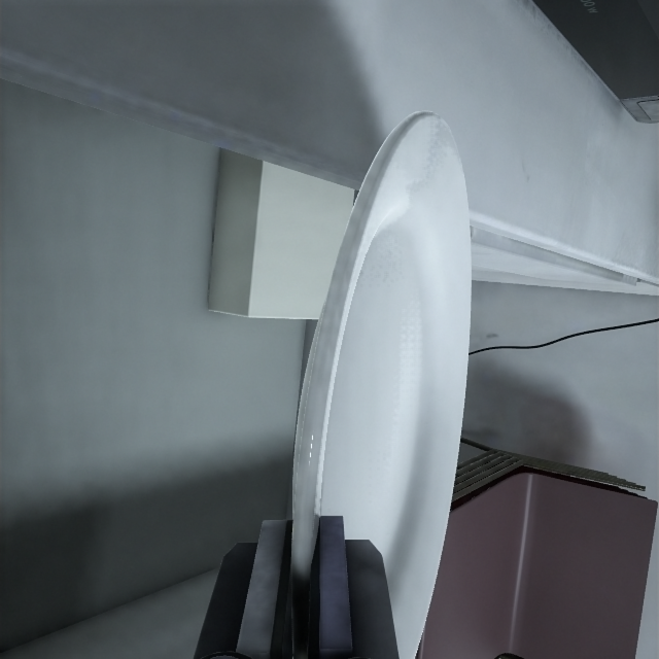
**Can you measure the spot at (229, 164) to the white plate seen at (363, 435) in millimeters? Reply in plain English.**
Straight-line distance, the spot at (229, 164) to the white plate seen at (363, 435): 313 mm.

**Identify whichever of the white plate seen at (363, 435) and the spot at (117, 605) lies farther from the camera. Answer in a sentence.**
Given the white plate seen at (363, 435) and the spot at (117, 605), the farther one from the lens is the spot at (117, 605).

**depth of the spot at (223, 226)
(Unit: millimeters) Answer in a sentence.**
Measured from the camera, the spot at (223, 226) is 441 mm away.

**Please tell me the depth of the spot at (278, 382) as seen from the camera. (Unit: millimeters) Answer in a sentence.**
The depth at the spot at (278, 382) is 527 mm.

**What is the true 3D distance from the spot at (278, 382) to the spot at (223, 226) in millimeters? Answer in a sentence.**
The actual distance between the spot at (278, 382) and the spot at (223, 226) is close to 157 mm.

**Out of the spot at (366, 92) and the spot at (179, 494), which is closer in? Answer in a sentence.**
Between the spot at (366, 92) and the spot at (179, 494), the lens is nearest to the spot at (366, 92).

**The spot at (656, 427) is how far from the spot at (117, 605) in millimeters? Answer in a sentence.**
A string stretched from the spot at (117, 605) to the spot at (656, 427) would measure 1473 mm.

